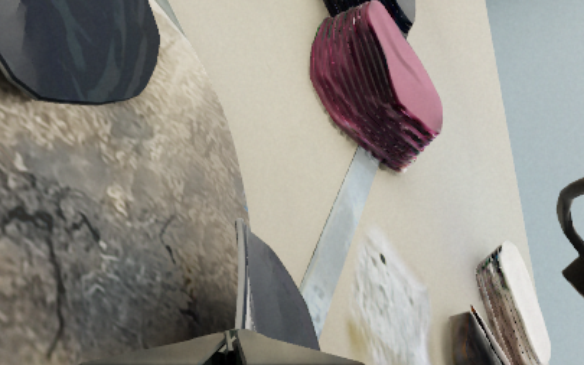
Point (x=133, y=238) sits 28 centimeters from the camera.
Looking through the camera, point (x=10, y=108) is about 25 centimeters away.
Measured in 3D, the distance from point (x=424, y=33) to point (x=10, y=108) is 63 centimeters.
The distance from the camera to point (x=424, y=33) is 82 centimeters.
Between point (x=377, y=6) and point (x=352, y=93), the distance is 8 centimeters.
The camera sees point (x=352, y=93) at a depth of 51 centimeters.
